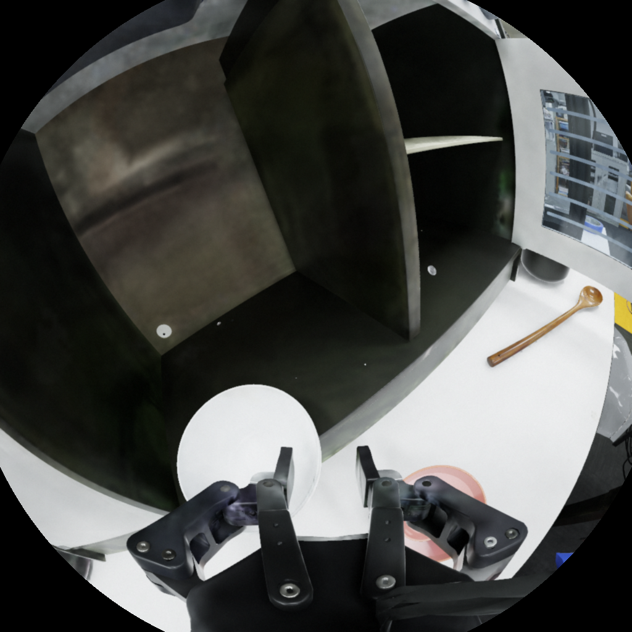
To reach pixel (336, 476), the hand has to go right.
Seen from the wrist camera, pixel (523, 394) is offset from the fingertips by twenty-five centimetres right.
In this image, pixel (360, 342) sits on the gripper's right.
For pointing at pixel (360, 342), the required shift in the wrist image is up.
